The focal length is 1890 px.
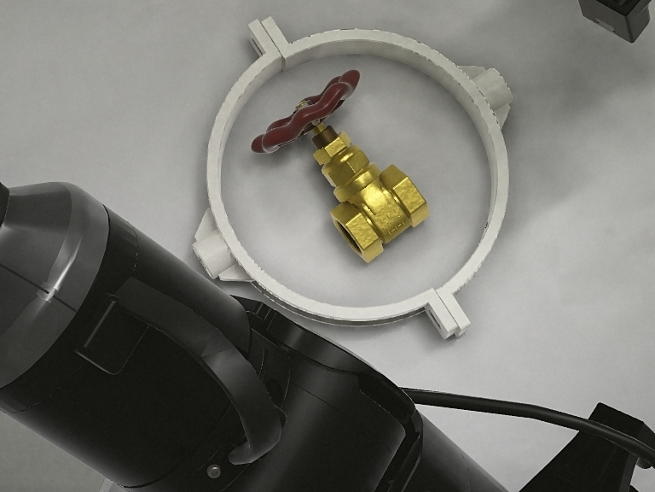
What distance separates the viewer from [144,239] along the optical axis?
47.2 cm

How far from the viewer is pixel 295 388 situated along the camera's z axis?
1.605ft

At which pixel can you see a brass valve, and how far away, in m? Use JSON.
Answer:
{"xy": [381, 200], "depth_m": 0.742}

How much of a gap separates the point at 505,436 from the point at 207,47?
0.199 m

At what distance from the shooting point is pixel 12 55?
0.774m

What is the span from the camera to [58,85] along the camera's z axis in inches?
30.40

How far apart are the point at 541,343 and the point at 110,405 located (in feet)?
1.080

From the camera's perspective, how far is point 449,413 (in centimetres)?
75.2

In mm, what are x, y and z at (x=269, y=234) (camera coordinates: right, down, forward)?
(-23, -5, 763)

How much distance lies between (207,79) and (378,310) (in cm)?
12.1

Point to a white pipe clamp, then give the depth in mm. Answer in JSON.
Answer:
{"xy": [211, 254], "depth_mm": 743}

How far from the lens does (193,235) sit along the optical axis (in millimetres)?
763

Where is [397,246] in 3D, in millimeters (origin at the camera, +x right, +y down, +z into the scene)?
(28, 0, 764)

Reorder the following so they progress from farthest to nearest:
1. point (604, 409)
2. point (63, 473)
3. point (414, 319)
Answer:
1. point (414, 319)
2. point (63, 473)
3. point (604, 409)

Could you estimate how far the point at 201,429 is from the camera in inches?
18.48

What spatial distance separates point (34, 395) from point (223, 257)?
29.1 centimetres

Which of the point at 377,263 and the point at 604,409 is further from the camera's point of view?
the point at 377,263

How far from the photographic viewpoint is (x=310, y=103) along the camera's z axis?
74.6 centimetres

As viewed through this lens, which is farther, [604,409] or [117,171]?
[117,171]
